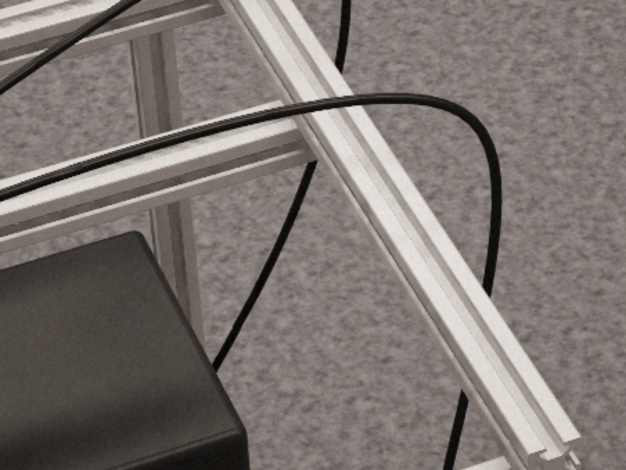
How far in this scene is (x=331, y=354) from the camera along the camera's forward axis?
5.671 feet

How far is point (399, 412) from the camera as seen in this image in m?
1.686

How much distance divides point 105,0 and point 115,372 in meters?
0.234

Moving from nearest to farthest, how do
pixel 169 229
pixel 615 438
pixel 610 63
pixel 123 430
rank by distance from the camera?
pixel 123 430 → pixel 169 229 → pixel 615 438 → pixel 610 63

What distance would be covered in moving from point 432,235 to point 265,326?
32.91 inches

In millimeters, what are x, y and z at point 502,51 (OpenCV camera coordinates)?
(146, -141, 1962)

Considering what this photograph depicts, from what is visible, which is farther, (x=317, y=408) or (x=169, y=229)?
(x=317, y=408)

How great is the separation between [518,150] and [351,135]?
0.913 m

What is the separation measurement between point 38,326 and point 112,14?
13.49 inches

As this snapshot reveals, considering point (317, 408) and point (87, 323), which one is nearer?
point (87, 323)

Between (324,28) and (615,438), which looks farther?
(324,28)

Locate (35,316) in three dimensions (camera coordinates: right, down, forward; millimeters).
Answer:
(-138, 41, 1263)

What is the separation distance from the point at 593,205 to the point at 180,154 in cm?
87.4

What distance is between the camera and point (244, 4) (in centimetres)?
102.7

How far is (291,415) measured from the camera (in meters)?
1.688

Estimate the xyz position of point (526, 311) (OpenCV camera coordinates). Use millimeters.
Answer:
(147, 52, 1751)

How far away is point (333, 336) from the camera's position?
1741mm

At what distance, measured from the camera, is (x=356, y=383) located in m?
1.707

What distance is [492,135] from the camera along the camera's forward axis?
6.201ft

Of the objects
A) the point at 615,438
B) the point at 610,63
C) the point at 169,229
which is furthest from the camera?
the point at 610,63

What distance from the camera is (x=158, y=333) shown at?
1251 mm

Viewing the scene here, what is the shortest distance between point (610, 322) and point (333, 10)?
40.6cm

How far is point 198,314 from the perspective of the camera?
1.376 metres
